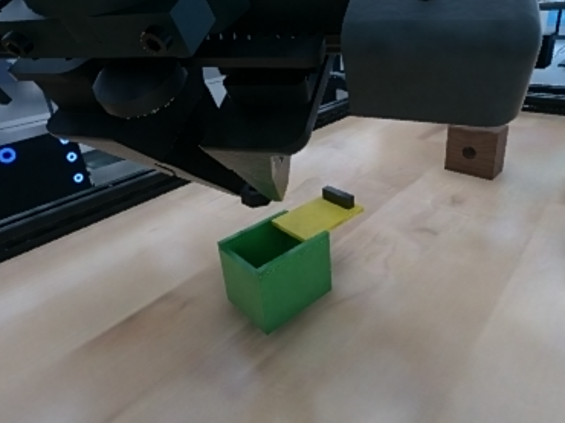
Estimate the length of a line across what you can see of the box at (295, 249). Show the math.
Physical span ≈ 8.2 cm
Endpoints: (227, 299), (358, 205)
Span in the image = √((358 - 227)² + (299 - 205)²) = 161 px
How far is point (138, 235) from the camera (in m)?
0.262
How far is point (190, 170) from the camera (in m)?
0.140
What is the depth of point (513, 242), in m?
0.230
